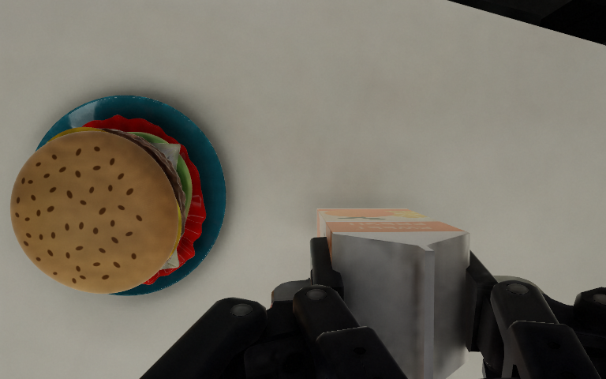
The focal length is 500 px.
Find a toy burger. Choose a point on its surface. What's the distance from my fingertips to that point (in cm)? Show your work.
Where the fingertips would meet: at (381, 260), depth ≈ 17.0 cm
Toy burger: at (84, 192), depth ≈ 18.5 cm
Ahead = object depth - fingertip depth = 18.5 - 17.0 = 1.5 cm
Right of the fingertips ≈ -10.8 cm
Down from the fingertips ≈ -2.3 cm
Straight-line distance = sqrt(ahead^2 + right^2 + down^2) = sqrt(1.5^2 + (-10.8)^2 + (-2.3)^2) = 11.1 cm
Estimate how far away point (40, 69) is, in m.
0.251
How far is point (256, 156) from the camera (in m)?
0.252
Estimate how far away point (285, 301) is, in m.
0.130
